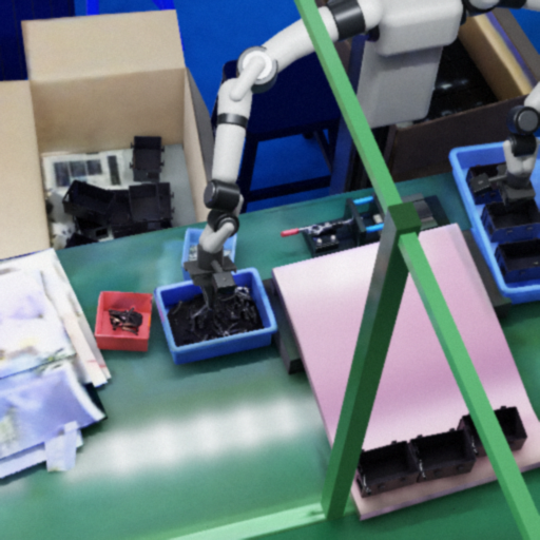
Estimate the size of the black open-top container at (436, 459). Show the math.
Actual size ≈ 12.9 cm
Edge pixels: (415, 459), (472, 447)
Apparent size = √((472 - 415)² + (459 - 447)²) = 58 px
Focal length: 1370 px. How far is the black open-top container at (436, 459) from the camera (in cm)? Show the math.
Depth = focal length × actual size / apparent size = 1370 × 12.9 / 58 = 304.7 cm
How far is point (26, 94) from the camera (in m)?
3.599
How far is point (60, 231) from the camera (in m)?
3.737
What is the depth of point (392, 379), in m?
2.976
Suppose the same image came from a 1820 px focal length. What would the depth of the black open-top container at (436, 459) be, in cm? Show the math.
Depth = focal length × actual size / apparent size = 1820 × 12.9 / 58 = 404.8 cm
